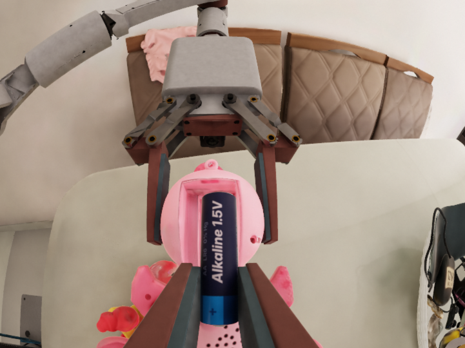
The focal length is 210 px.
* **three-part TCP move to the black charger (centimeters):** 35.2 right / 9.1 down / 10.3 forward
